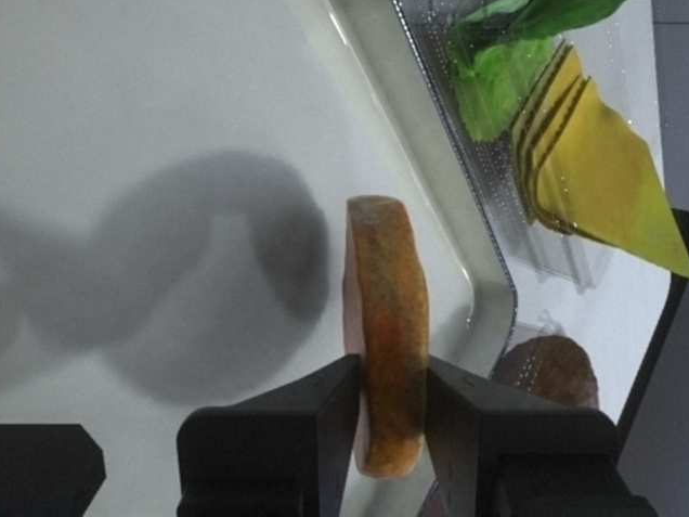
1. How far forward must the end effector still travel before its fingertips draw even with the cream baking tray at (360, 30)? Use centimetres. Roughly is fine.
~8cm
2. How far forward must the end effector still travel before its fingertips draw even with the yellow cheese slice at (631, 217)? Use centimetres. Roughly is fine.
~16cm
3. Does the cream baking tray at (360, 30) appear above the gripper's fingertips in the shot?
yes
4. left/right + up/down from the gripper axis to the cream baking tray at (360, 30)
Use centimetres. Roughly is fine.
left 1cm and up 11cm
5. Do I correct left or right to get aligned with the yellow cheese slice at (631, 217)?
right
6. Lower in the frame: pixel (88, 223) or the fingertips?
the fingertips
